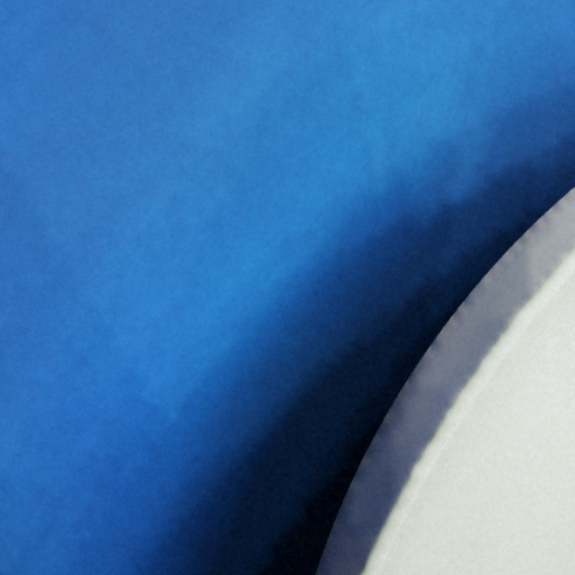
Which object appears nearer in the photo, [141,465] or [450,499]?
[141,465]

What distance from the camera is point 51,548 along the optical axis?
0.137 metres

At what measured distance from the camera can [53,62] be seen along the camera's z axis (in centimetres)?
11.5

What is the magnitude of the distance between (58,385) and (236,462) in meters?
0.030

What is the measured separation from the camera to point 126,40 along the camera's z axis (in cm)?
11.8

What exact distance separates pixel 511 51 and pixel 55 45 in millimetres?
65

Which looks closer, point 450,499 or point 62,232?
point 62,232

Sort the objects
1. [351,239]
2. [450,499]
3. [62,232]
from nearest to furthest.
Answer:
1. [62,232]
2. [351,239]
3. [450,499]

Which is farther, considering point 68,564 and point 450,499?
point 450,499

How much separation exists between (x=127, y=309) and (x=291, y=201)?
2.5cm

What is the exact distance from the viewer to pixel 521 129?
0.498 feet

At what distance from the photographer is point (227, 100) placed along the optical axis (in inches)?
4.98

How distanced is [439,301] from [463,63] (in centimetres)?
3.5

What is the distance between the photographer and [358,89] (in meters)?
0.135

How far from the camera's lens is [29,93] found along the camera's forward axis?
11.5 cm

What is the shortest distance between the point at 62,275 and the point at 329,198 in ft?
0.121

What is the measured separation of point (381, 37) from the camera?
0.440 feet

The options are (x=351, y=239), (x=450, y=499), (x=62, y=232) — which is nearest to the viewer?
(x=62, y=232)

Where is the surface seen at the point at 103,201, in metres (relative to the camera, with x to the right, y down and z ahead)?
(-0.021, -0.010, 0.123)

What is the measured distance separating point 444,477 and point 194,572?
42 millimetres

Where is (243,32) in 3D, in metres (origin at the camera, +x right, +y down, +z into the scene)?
(-0.005, -0.030, 0.124)

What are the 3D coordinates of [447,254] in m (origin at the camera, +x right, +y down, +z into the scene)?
(0.023, -0.005, 0.153)

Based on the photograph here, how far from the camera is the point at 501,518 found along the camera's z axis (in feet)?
0.581
